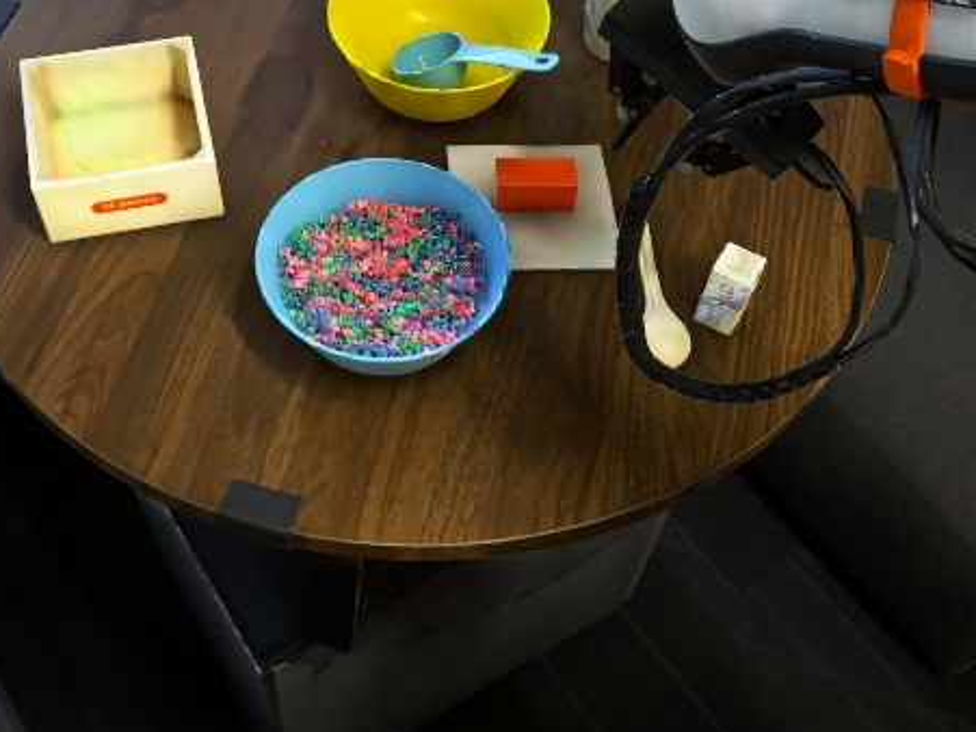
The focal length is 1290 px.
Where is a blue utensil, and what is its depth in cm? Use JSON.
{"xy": [440, 50], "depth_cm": 105.2}
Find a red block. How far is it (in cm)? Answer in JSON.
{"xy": [555, 176], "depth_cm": 96.7}
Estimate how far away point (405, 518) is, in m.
0.852
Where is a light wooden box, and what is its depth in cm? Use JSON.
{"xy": [150, 137], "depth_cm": 101.6}
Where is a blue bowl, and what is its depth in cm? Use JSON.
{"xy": [449, 195], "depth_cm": 93.0}
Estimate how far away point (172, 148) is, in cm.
101.1
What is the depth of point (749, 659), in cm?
189.1
